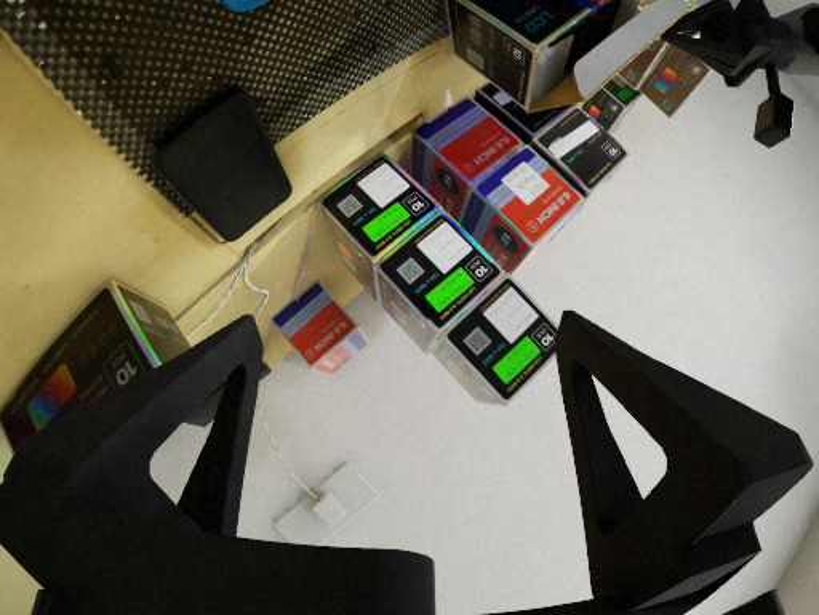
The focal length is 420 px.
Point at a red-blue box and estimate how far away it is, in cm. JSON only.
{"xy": [525, 223], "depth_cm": 42.8}
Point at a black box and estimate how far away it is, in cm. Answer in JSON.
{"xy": [413, 300], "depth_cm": 40.7}
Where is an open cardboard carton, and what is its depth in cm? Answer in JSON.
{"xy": [528, 63], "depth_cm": 27.9}
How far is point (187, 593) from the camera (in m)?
0.036
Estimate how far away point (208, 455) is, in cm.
9.7
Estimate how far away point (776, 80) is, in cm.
24.2
